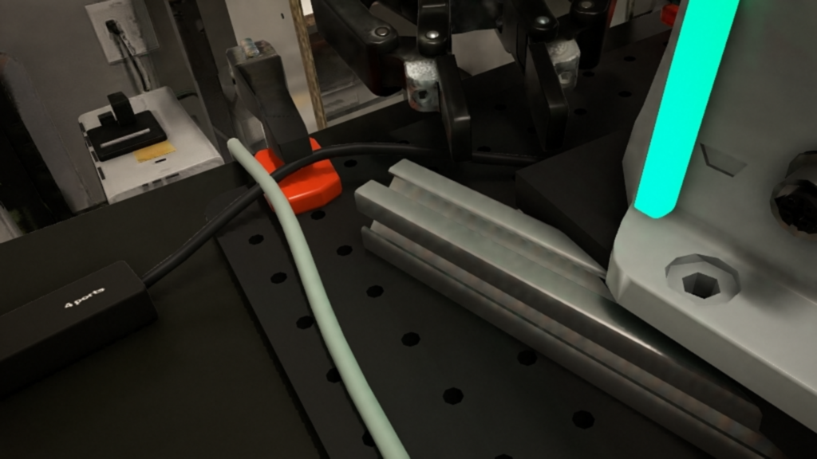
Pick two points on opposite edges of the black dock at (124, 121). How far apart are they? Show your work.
Actual size ≈ 13.6 cm
Edges: (87, 134), (151, 112)
Size in the image = sqrt((151 - 87)^2 + (134 - 112)^2) = 68 px
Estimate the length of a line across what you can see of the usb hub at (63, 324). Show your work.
Actual size ≈ 2.6 cm
Edges: (48, 294), (80, 357)
Size in the image = sqrt((80 - 48)^2 + (357 - 294)^2) = 71 px
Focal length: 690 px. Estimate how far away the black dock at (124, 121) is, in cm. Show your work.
Distance from the camera = focal length * actual size / size in the image = 690 * 13.6 / 68 = 138.0 cm
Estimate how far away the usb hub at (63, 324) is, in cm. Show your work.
Distance from the camera = focal length * actual size / size in the image = 690 * 2.6 / 71 = 25.3 cm
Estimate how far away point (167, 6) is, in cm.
147.8
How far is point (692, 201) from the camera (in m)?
0.17
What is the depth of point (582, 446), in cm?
17.9
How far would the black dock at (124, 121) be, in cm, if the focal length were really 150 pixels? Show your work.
Distance from the camera = focal length * actual size / size in the image = 150 * 13.6 / 68 = 30.0 cm
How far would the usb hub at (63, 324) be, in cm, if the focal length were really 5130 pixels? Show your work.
Distance from the camera = focal length * actual size / size in the image = 5130 * 2.6 / 71 = 187.9 cm
